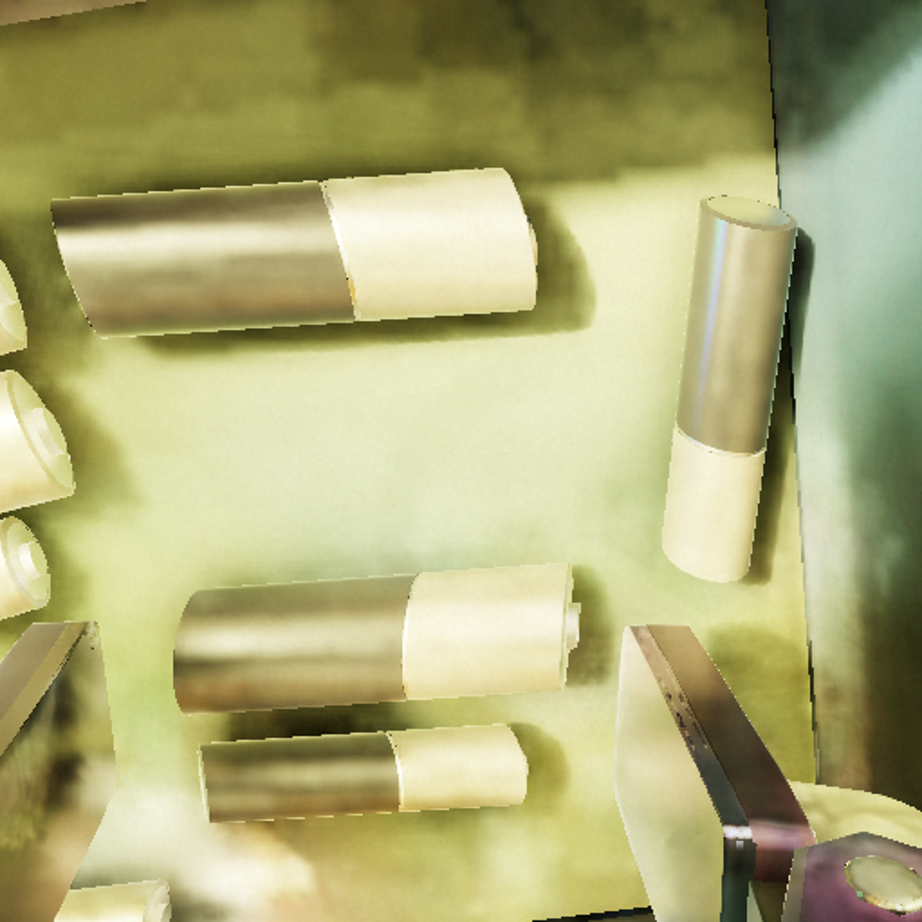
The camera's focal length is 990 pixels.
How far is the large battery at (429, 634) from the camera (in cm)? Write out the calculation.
Physical size ≈ 4.9 cm
Endpoints: (173, 652), (579, 625)
Apparent size = √((579 − 173)² + (652 − 625)²) = 407 px
Depth = focal length × physical size ÷ apparent size = 990 × 4.9 ÷ 407 = 11.9 cm
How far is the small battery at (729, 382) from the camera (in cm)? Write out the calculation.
Physical size ≈ 4.3 cm
Endpoints: (707, 580), (750, 198)
Apparent size = √((750 − 707)² + (580 − 198)²) = 384 px
Depth = focal length × physical size ÷ apparent size = 990 × 4.3 ÷ 384 = 11.1 cm
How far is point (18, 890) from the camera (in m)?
0.084
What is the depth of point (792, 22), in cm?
10.7
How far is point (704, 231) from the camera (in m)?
0.108
